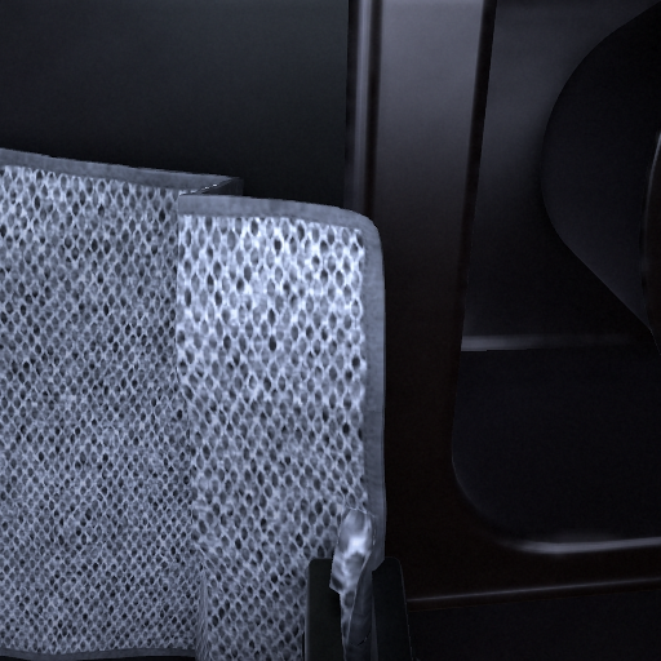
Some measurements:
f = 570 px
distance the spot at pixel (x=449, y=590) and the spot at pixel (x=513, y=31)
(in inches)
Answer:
about 11.7 inches
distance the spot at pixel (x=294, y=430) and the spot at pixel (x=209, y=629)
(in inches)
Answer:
about 2.7 inches
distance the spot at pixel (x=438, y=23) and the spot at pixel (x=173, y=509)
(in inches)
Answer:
about 6.8 inches
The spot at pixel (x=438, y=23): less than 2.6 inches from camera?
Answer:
no
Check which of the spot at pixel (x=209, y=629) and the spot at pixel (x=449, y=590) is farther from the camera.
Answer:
the spot at pixel (x=449, y=590)
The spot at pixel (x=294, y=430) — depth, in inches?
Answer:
about 5.2 inches
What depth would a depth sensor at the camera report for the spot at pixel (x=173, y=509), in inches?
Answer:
about 7.8 inches
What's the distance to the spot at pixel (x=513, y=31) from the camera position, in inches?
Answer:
about 12.9 inches
